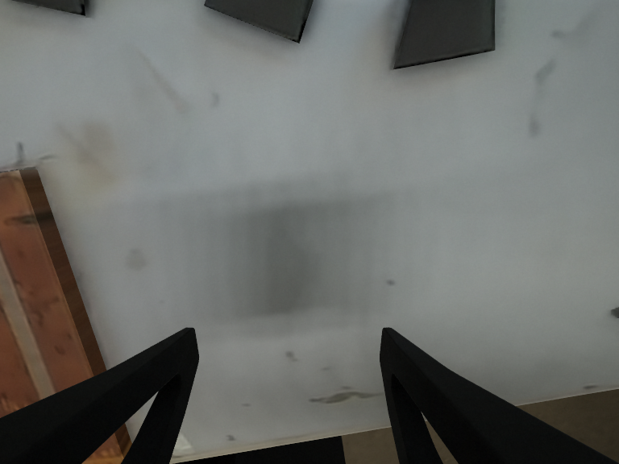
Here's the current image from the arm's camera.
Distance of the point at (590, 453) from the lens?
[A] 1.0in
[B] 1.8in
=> [B] 1.8in
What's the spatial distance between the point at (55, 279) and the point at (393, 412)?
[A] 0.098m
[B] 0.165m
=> [B] 0.165m
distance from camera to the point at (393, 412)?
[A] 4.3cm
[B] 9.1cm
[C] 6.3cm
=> [B] 9.1cm
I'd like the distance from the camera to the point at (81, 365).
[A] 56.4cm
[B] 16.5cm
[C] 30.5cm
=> [B] 16.5cm
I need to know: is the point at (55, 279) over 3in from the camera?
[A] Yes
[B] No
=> [A] Yes
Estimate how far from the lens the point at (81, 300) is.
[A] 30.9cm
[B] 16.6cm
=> [B] 16.6cm
